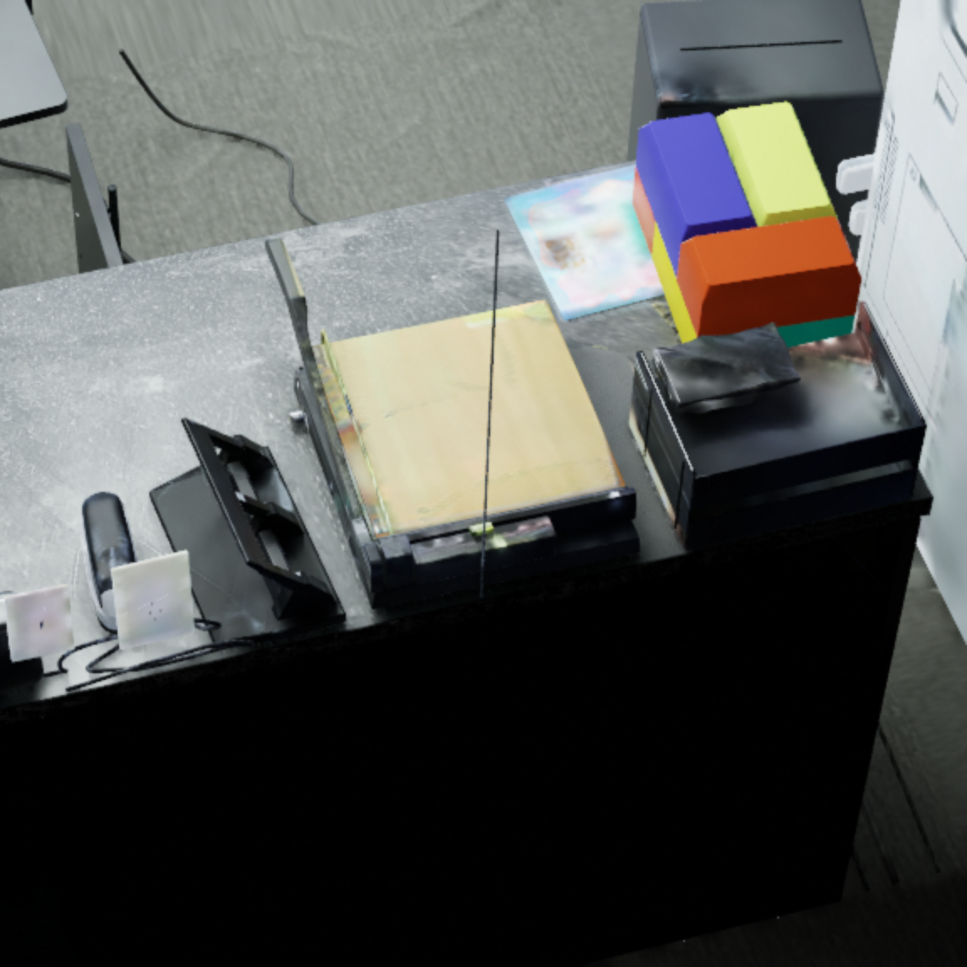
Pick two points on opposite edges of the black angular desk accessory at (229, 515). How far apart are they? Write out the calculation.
Real size ~ 27.4 cm
Edge pixels: (187, 418), (284, 639)
Size in the image = sqrt((284 - 187)**2 + (639 - 418)**2) = 241 px
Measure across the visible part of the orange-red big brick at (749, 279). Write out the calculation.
Real size ~ 20.9 cm
Edge pixels: (680, 290), (856, 263)
Size in the image = sqrt((856 - 680)**2 + (290 - 263)**2) = 178 px
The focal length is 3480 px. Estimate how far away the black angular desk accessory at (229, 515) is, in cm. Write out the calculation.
Depth = focal length * real size / size in the image = 3480 * 27.4 / 241 = 395.7 cm
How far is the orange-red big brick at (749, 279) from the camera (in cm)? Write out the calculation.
Depth = focal length * real size / size in the image = 3480 * 20.9 / 178 = 408.6 cm
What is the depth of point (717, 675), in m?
4.190
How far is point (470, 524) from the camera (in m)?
3.904
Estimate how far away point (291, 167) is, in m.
5.562
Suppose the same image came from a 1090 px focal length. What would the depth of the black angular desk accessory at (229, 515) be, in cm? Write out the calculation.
Depth = focal length * real size / size in the image = 1090 * 27.4 / 241 = 123.9 cm
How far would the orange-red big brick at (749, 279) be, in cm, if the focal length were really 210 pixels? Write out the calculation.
Depth = focal length * real size / size in the image = 210 * 20.9 / 178 = 24.7 cm
